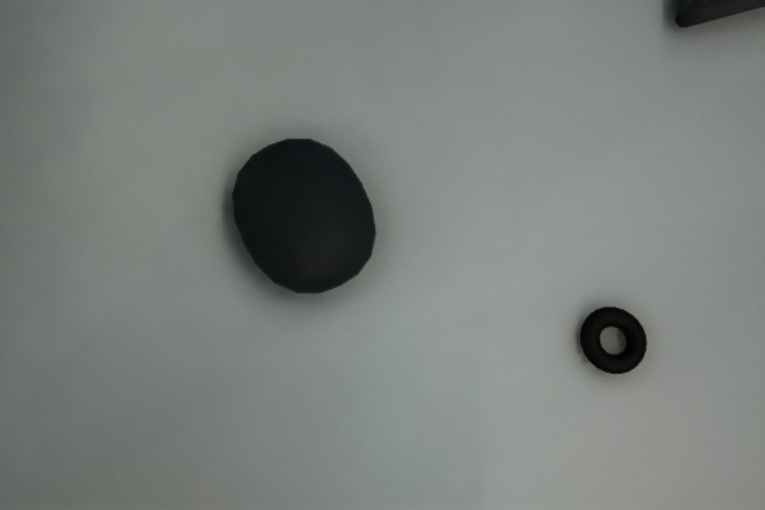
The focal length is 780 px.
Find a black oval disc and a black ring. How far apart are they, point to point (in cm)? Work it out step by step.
Black oval disc: pixel (327, 204), depth: about 27.8 cm
Black ring: pixel (612, 315), depth: about 29.3 cm
Gap across the image: about 11.5 cm
Depth gap = 29.3 - 27.8 = 1.5 cm
Distance = sqrt(gap across the image^2 + depth gap^2) = sqrt(11.5^2 + 1.5^2) = 11.6 cm
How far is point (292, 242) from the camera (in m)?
0.276
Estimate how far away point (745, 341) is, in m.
0.299
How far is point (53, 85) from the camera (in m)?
0.319
